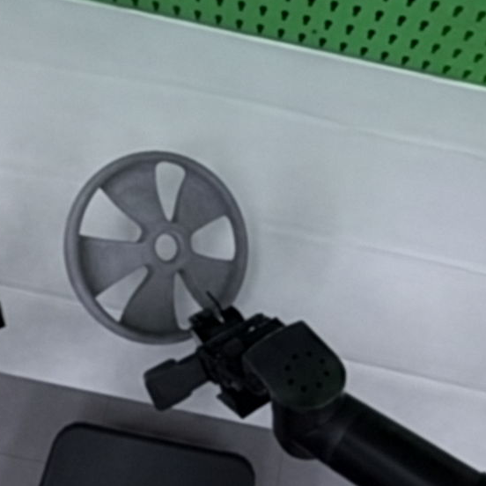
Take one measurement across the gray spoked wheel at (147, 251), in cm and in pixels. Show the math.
Physical size ≈ 29.2 cm
Endpoints: (78, 300), (232, 194)
Apparent size = √((232 − 78)² + (300 − 194)²) = 187 px
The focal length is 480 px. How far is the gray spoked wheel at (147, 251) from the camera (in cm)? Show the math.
Distance from the camera = focal length × physical size / apparent size = 480 × 29.2 / 187 = 75.0 cm
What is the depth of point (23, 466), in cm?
152.6
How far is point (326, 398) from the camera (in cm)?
45.4
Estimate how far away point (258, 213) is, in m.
0.984
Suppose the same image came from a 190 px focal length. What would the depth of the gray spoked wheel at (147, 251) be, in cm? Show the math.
Distance from the camera = focal length × physical size / apparent size = 190 × 29.2 / 187 = 29.7 cm
